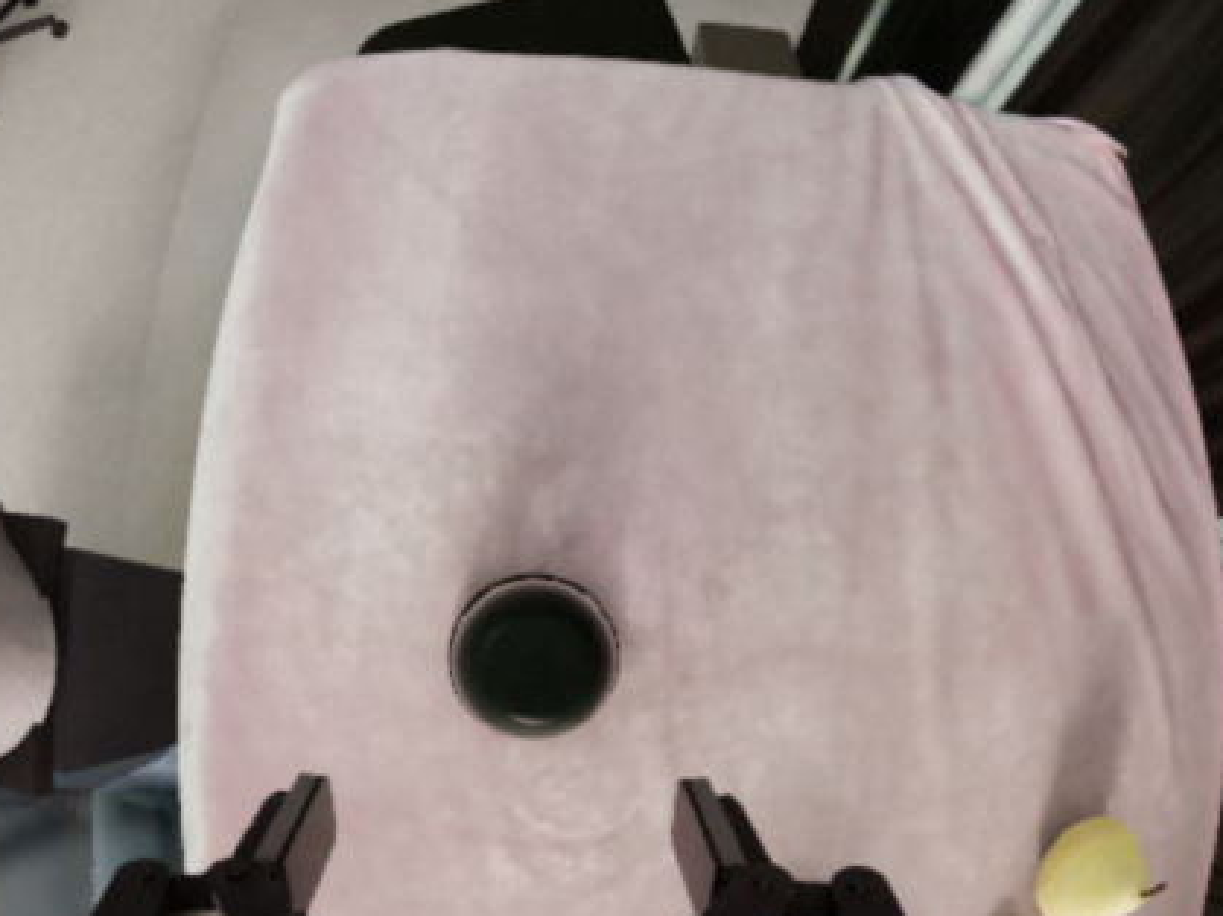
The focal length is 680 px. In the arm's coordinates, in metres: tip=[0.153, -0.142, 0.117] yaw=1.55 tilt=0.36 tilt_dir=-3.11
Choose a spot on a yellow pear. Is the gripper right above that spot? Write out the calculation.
Yellow pear: pixel (1096, 867)
Where the gripper would land: (513, 733)
Offset right in the image ≈ 0.324 m
Offset up in the image ≈ -0.128 m
Image right, in the arm's axes = (cos(yaw), sin(yaw)) = (cos(1.55), sin(1.55)) = (0.021, 1.000)
Image up, in the arm's axes = (-sin(yaw), cos(yaw)) = (-1.000, 0.021)
Move = offset right · image right + offset up · image up = 0.324 · (0.021, 1.000) + (-0.128) · (-1.000, 0.021) = (0.135, 0.321) m
Target = tip + move = (0.153, -0.142) + (0.135, 0.321) = (0.288, 0.179) m
Distance to move = √(0.135² + 0.321²) = 0.348 m
Lined up (within 0.02 m)? 0.348 ≥ 0.02, so no
